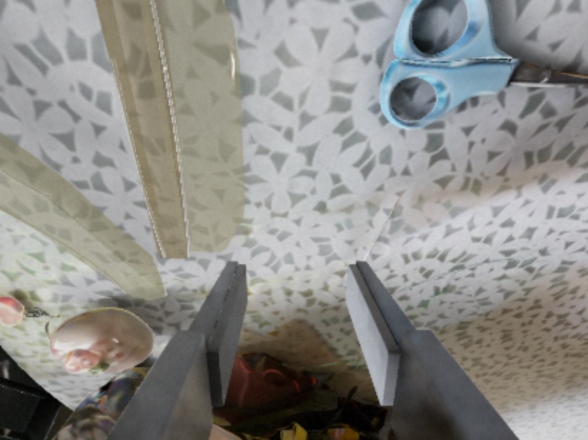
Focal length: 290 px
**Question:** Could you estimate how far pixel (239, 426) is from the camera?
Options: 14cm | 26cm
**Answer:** 26cm

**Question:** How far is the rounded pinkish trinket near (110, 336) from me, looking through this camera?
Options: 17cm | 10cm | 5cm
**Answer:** 17cm

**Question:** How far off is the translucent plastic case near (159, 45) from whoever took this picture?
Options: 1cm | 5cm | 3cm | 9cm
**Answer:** 9cm

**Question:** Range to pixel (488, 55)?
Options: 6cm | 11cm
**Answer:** 11cm

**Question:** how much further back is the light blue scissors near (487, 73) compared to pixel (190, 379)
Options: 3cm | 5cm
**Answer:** 5cm

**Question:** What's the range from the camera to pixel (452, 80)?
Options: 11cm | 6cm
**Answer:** 11cm

